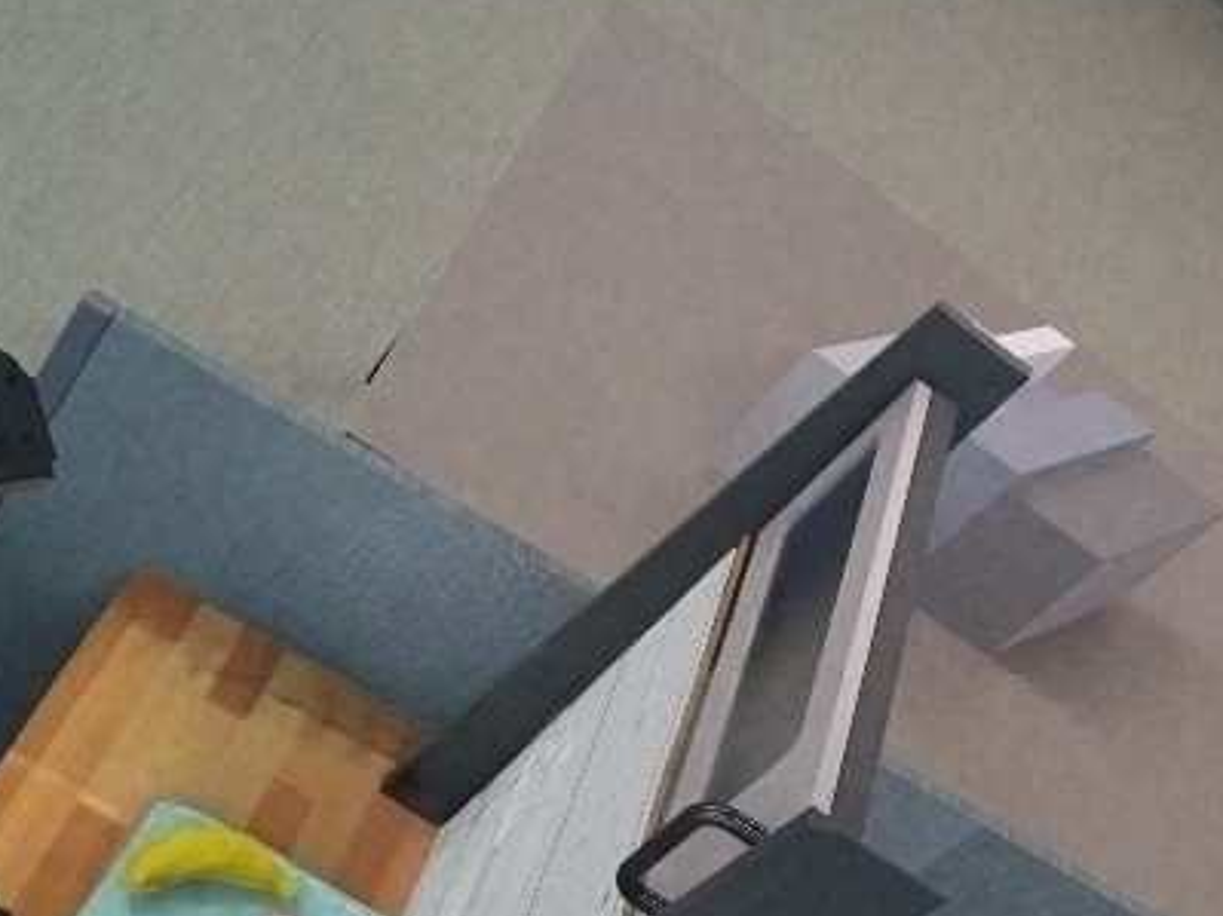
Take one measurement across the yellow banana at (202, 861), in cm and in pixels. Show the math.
True size ≈ 8.6 cm
Endpoints: (132, 857), (281, 867)
Size in the image = √((281 - 132)² + (867 - 857)²) = 149 px
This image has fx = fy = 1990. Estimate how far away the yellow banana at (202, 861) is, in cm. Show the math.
Distance = focal length × true size / size in the image = 1990 × 8.6 / 149 = 114.9 cm
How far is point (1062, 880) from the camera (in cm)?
133.3
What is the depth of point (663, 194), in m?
1.78
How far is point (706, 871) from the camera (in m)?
0.81
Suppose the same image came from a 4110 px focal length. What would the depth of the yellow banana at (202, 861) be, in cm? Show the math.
Distance = focal length × true size / size in the image = 4110 × 8.6 / 149 = 237.2 cm
